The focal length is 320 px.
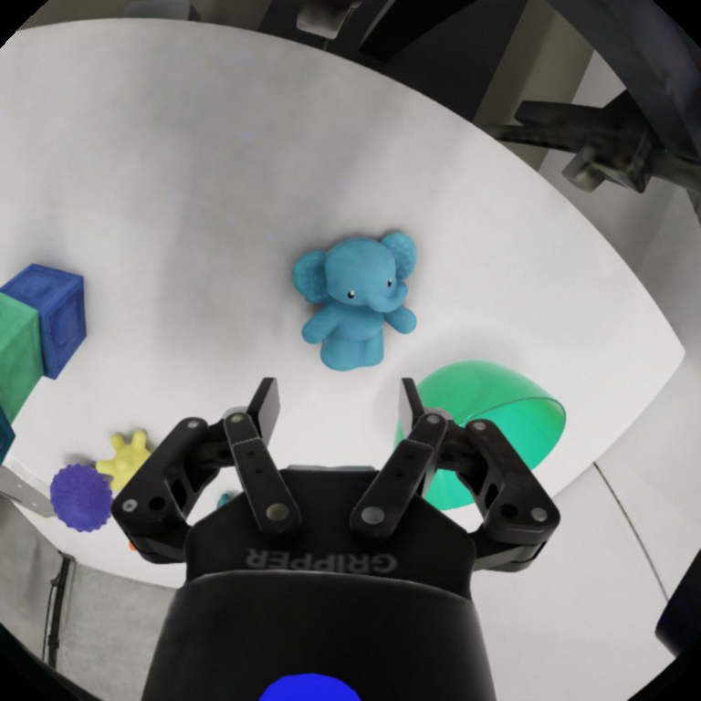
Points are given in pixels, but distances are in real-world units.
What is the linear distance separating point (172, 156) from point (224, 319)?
11.3cm

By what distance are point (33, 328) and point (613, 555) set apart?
2.950 feet

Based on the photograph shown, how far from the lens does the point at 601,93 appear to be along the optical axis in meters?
0.548

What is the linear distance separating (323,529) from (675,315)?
2.512 ft

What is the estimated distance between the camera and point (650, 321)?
28.8cm

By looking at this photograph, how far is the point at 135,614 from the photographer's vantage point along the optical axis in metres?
0.569

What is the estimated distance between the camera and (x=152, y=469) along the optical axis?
91mm

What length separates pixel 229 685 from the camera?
0.024m

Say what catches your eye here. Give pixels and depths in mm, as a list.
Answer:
- light blue toy (359, 309): 190 mm
- purple ball (91, 503): 240 mm
- blue block (41, 288): 133 mm

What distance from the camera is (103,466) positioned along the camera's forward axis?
0.721 feet

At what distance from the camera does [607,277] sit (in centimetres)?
23.4

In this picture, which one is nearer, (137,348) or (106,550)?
(137,348)

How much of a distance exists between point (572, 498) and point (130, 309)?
0.847m

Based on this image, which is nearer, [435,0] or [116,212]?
[116,212]

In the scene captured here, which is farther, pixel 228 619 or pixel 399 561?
pixel 399 561

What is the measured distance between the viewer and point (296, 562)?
6.8cm

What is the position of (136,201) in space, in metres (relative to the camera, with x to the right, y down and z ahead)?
(-0.128, -0.089, 0.146)

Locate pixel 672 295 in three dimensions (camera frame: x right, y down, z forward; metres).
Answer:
(0.679, -0.117, 0.419)
